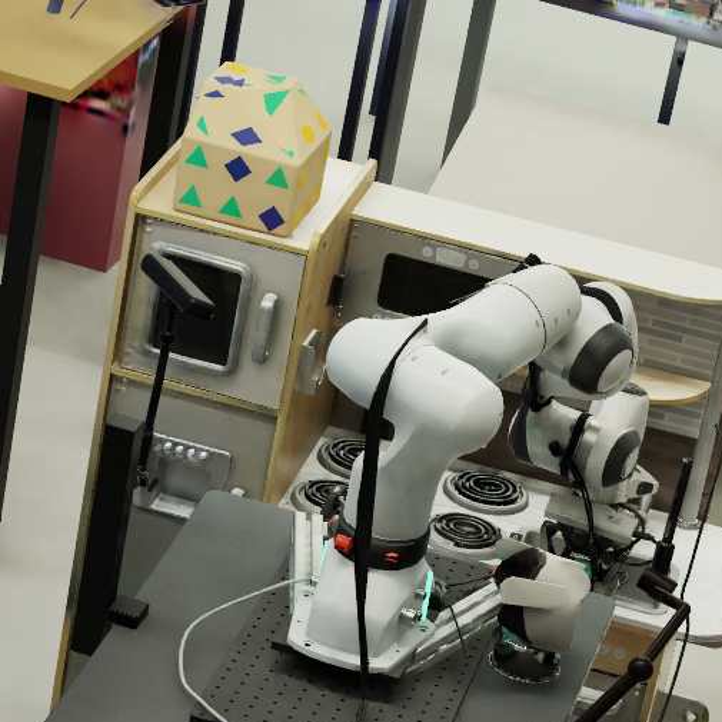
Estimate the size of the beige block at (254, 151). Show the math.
True span ≈ 24.2 cm
Edges: (236, 227), (274, 72)
Apparent span = sqrt((274 - 236)^2 + (227 - 72)^2) = 160 px
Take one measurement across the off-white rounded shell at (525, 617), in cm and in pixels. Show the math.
True span ≈ 17.5 cm
Edges: (507, 677), (547, 552)
Apparent span = sqrt((547 - 507)^2 + (677 - 552)^2) = 131 px
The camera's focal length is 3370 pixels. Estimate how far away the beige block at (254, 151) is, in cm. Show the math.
Depth = focal length * true span / apparent span = 3370 * 24.2 / 160 = 509.7 cm
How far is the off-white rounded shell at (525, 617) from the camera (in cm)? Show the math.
Depth = focal length * true span / apparent span = 3370 * 17.5 / 131 = 450.2 cm
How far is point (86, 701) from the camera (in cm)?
415.6
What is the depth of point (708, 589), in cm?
507.0
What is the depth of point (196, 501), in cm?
505.9
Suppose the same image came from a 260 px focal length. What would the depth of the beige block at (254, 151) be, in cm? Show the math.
Depth = focal length * true span / apparent span = 260 * 24.2 / 160 = 39.3 cm
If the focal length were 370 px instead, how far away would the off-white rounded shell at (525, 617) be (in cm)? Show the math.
Depth = focal length * true span / apparent span = 370 * 17.5 / 131 = 49.4 cm
